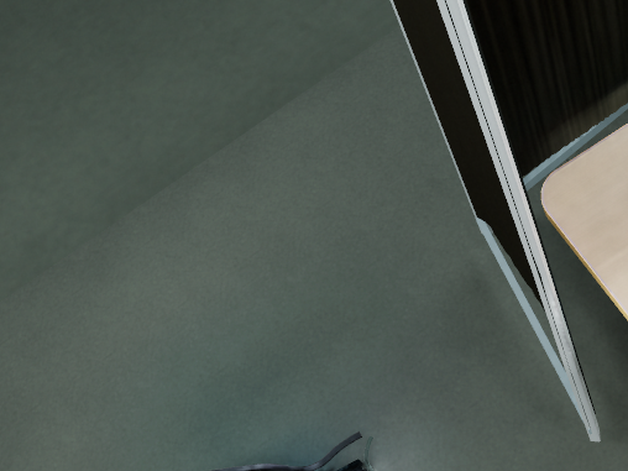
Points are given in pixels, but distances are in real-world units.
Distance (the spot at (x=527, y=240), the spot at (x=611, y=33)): 0.84 m
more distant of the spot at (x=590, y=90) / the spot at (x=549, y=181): the spot at (x=590, y=90)
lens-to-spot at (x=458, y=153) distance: 2.04 m
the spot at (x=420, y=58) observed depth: 1.80 m
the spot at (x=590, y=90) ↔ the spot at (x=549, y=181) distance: 0.54 m
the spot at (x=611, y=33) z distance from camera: 2.07 m
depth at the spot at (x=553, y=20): 1.95 m
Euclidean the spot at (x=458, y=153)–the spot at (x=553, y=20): 0.29 m
